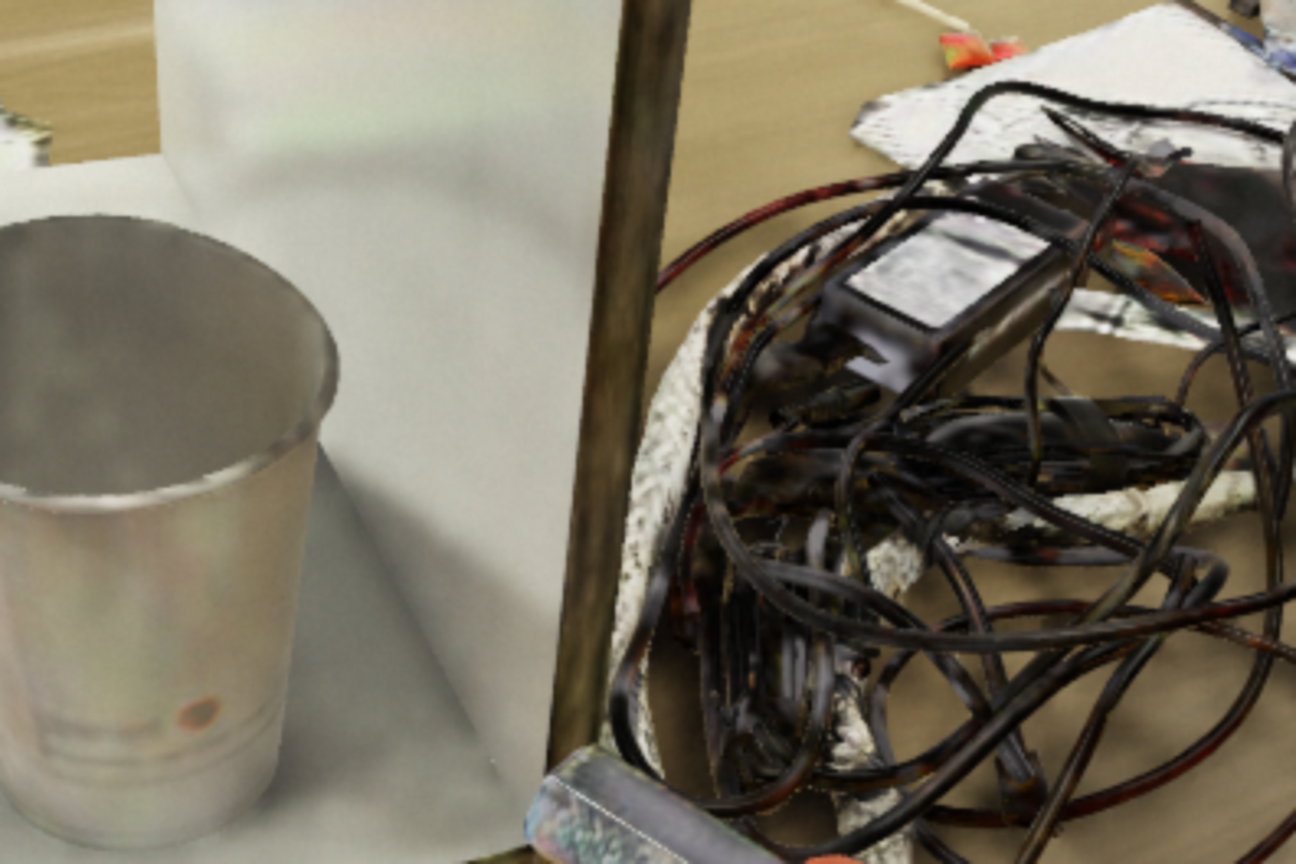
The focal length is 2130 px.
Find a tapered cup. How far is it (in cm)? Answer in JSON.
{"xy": [129, 544], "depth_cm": 38.1}
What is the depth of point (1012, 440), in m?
0.60
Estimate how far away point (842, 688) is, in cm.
52.7
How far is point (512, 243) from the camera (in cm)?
40.5
